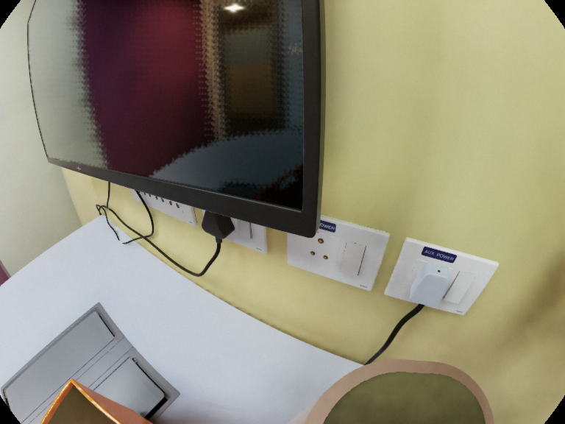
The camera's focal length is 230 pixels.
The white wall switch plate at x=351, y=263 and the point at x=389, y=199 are 85 mm apart.
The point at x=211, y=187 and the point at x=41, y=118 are 714 mm apart.
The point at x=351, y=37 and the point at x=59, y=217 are 1917 mm apart.
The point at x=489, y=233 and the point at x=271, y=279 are 306 mm apart.
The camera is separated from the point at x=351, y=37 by 154 mm.
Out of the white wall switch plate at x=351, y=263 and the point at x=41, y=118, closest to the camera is the white wall switch plate at x=351, y=263.
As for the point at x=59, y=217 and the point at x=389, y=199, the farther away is the point at x=59, y=217.
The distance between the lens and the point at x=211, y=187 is 176 mm.
